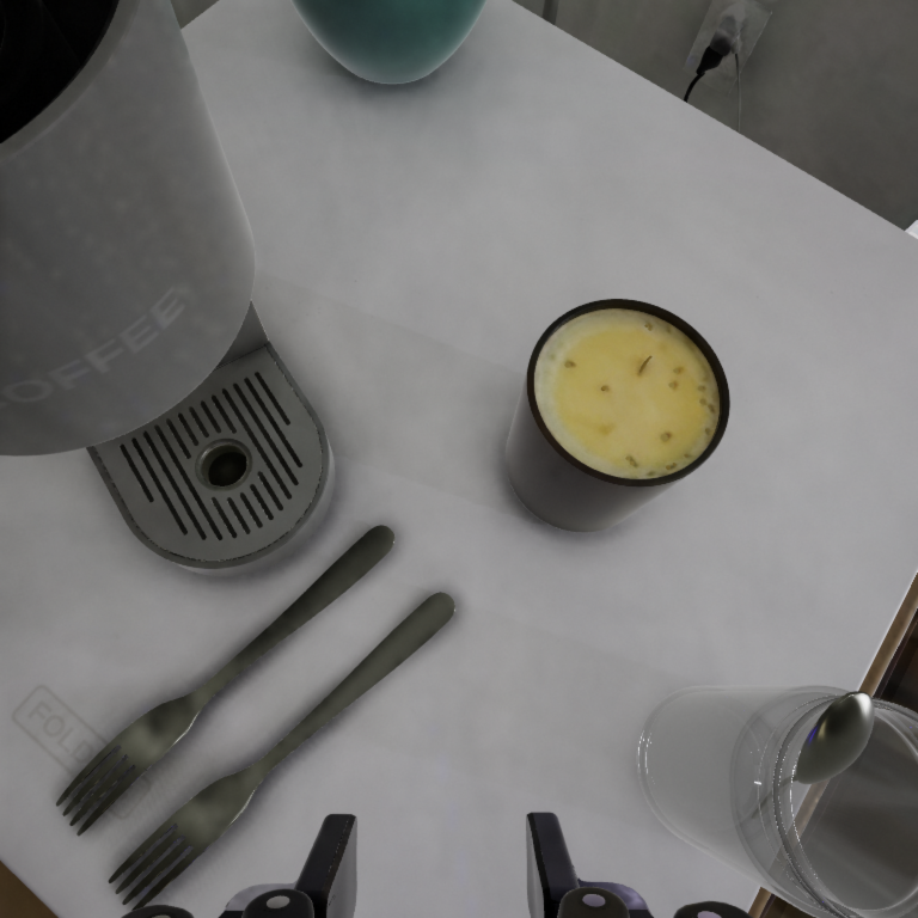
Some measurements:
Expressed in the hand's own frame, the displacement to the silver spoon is 0.12 m right, 0.02 m up and 0.04 m forward.
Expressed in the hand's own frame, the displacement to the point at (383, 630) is 0.04 m left, 0.02 m up and 0.18 m forward.
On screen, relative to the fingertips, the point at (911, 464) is higher.
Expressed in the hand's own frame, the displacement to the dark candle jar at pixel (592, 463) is 0.06 m right, 0.10 m up and 0.11 m forward.
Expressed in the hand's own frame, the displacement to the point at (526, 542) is 0.04 m right, 0.07 m up and 0.20 m forward.
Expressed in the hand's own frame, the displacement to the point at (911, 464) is 0.27 m right, 0.11 m up and 0.22 m forward.
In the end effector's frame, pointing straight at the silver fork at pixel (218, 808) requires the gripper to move down.
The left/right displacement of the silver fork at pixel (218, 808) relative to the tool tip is 0.10 m left.
